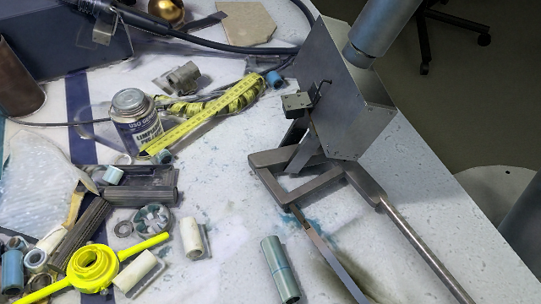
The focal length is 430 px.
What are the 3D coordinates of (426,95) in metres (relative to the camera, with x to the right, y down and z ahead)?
(0.643, -0.232, 1.764)

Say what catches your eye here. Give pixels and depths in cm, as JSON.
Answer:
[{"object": "bubble wrap sheet", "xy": [24, 200], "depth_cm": 55.9}, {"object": "yellow measuring tape", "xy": [221, 105], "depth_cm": 66.5}, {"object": "white tube", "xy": [143, 267], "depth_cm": 50.5}, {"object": "yellow pipe threading die", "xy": [89, 277], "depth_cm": 49.6}, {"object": "dark grey ribbed handle", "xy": [91, 224], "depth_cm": 54.6}, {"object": "beige board", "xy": [244, 28], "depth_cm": 83.5}]

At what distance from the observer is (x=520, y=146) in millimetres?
1570

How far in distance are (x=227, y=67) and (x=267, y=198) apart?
29.5 cm

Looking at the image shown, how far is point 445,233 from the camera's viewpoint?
53.8cm

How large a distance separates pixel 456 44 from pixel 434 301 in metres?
1.767

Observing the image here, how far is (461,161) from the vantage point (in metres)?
1.537

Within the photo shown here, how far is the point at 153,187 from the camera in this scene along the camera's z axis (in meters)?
0.573

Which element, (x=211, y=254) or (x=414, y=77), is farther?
(x=414, y=77)

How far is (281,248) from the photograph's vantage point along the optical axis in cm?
51.1

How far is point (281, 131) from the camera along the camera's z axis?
0.663 meters

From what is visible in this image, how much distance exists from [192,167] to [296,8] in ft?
1.454

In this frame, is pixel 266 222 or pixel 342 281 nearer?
pixel 342 281

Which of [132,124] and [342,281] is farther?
[132,124]

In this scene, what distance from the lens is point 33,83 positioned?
27.72 inches

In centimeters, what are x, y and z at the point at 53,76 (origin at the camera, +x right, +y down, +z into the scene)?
(-38.3, -13.4, 75.6)

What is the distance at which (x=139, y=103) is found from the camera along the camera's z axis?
58.0 cm

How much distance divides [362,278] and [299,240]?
8.8cm
